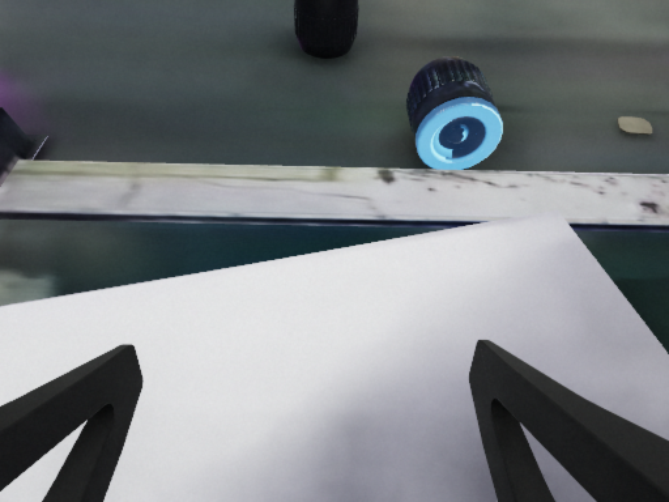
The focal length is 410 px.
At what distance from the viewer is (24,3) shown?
17.26 inches

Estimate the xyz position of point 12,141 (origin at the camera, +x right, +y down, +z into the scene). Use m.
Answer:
(-0.220, -0.075, 0.279)

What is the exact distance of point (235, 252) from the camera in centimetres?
25.1

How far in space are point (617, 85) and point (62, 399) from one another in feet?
1.549

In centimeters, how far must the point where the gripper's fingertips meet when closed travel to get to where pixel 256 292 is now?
8.3

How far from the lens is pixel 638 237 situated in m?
0.268

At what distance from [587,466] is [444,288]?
0.426ft

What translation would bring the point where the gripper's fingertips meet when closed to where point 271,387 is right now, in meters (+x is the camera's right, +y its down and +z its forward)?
(-0.017, 0.025, 0.053)

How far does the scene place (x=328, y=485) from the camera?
0.142 m

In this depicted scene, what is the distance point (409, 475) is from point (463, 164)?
0.712ft

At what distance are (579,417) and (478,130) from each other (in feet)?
0.806

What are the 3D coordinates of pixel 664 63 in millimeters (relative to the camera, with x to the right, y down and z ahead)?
(328, -186, 406)

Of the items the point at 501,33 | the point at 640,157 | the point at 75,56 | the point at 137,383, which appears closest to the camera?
the point at 137,383

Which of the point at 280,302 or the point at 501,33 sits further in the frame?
the point at 501,33

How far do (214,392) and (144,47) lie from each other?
36.9 centimetres

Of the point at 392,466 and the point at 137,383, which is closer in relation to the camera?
the point at 137,383

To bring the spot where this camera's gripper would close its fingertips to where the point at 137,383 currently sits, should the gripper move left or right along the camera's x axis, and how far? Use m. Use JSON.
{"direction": "left", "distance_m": 0.044}

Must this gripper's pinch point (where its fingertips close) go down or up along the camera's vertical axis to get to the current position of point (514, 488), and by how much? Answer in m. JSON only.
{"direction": "down", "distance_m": 0.021}

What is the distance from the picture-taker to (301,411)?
157 mm

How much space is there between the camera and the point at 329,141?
320 mm

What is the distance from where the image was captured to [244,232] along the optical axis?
0.856 feet

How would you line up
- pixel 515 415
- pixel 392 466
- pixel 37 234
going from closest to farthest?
pixel 515 415 → pixel 392 466 → pixel 37 234

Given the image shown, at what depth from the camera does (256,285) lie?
0.189 meters

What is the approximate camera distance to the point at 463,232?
0.212 meters

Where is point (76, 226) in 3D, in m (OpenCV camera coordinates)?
(-0.164, -0.015, 0.259)

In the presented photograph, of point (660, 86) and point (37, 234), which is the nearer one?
point (37, 234)

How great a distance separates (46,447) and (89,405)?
1.2 cm
